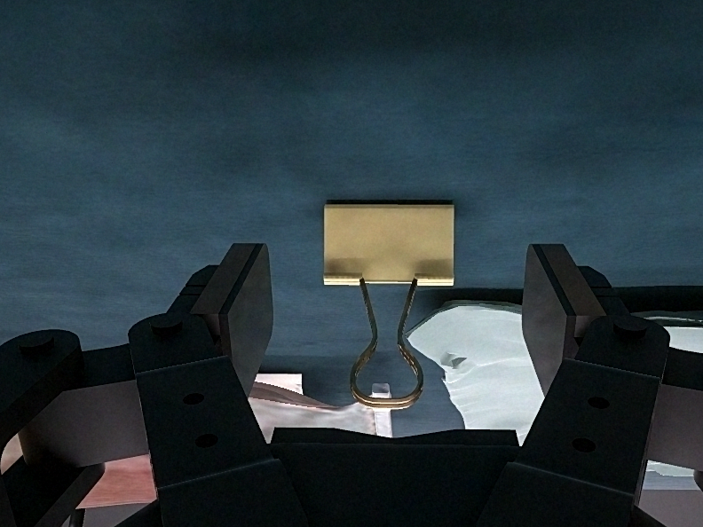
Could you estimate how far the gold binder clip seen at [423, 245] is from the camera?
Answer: Approximately 7.0 inches.
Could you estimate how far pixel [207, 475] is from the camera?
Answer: Approximately 2.8 inches.
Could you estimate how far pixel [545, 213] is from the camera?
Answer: Approximately 7.2 inches.
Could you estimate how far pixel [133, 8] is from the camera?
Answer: Approximately 4.6 inches.
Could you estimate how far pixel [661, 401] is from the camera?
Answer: Approximately 4.2 inches.
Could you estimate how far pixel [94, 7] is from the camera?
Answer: Approximately 4.6 inches.
